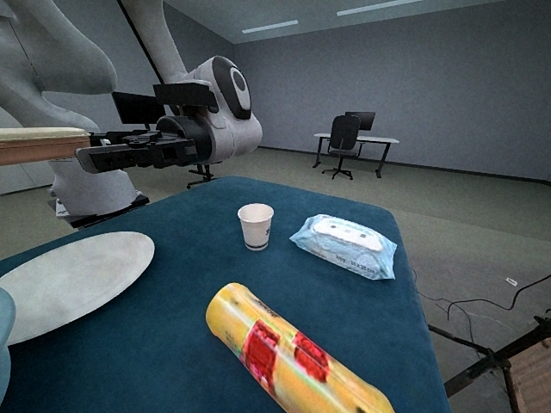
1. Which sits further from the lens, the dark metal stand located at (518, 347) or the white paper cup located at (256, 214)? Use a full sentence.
Comparing the white paper cup located at (256, 214) with the dark metal stand located at (518, 347), the object at greater depth is the dark metal stand.
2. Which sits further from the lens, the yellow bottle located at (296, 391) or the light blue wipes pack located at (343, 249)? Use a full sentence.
Comparing the light blue wipes pack located at (343, 249) with the yellow bottle located at (296, 391), the object at greater depth is the light blue wipes pack.
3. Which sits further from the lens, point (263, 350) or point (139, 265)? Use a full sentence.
Comparing point (139, 265) with point (263, 350), the object at greater depth is point (139, 265).
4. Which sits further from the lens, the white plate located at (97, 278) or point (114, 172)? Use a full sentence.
Comparing point (114, 172) with the white plate located at (97, 278), the object at greater depth is point (114, 172).
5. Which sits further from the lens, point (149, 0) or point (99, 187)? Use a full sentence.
Comparing point (99, 187) with point (149, 0), the object at greater depth is point (99, 187).
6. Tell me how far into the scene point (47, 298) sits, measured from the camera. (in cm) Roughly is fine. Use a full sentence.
Point (47, 298) has a depth from the camera of 24cm.
